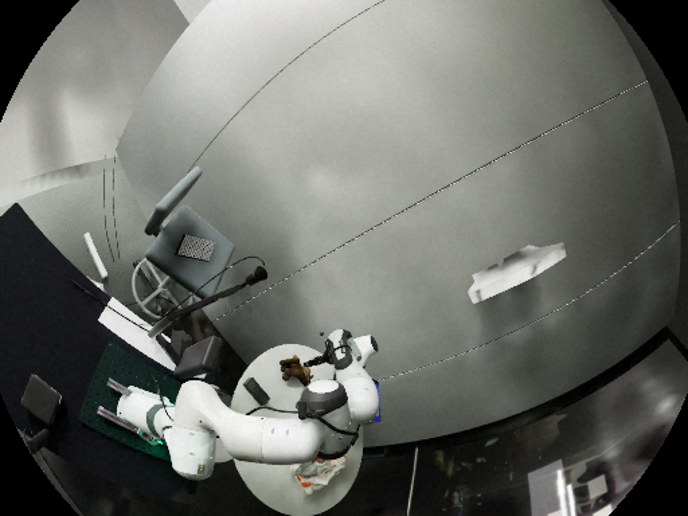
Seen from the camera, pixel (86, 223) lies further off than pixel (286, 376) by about 18.5cm.
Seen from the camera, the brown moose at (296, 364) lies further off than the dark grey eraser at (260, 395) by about 23.7cm.
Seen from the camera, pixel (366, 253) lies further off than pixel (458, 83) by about 45.1cm.
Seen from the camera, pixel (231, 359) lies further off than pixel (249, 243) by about 43.1cm.
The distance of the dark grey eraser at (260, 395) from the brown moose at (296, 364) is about 26.8cm.
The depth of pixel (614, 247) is 90.0cm.
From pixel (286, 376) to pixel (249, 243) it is 86.7cm.
